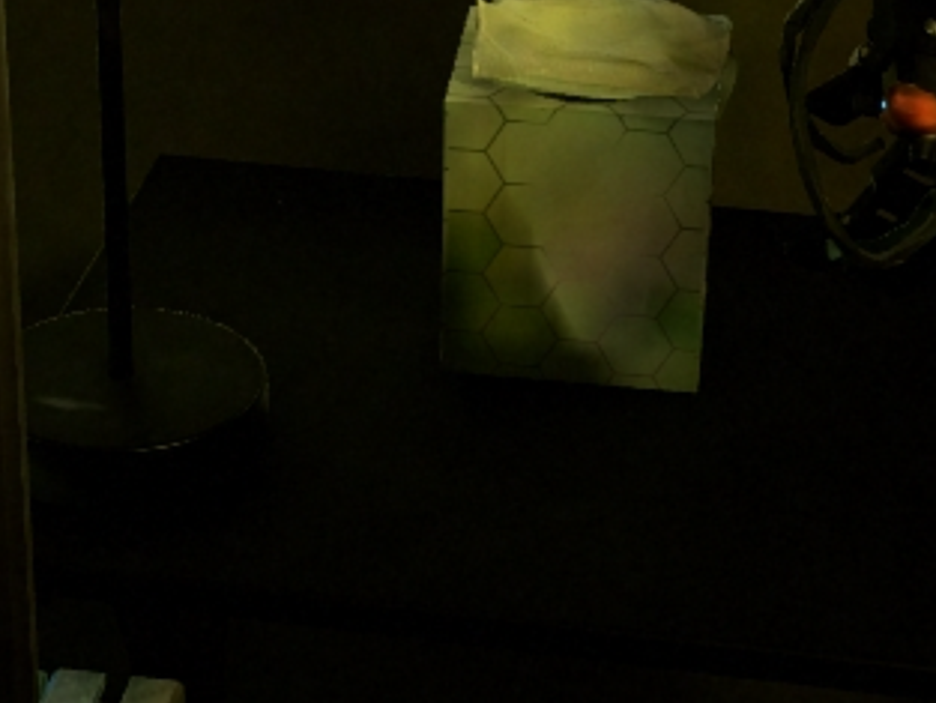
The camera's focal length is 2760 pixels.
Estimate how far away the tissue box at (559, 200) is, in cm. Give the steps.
Real span ≈ 11.2 cm
Edges: (442, 186), (711, 219)
Apparent span = √((711 − 442)² + (219 − 186)²) = 271 px
Depth = focal length × real span / apparent span = 2760 × 11.2 / 271 = 114.1 cm
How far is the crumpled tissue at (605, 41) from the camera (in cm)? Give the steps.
Real span ≈ 10.7 cm
Edges: (475, 34), (729, 49)
Apparent span = √((729 − 475)² + (49 − 34)²) = 254 px
Depth = focal length × real span / apparent span = 2760 × 10.7 / 254 = 116.3 cm
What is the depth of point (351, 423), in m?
1.15
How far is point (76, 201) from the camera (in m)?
1.52
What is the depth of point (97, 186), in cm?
151.6
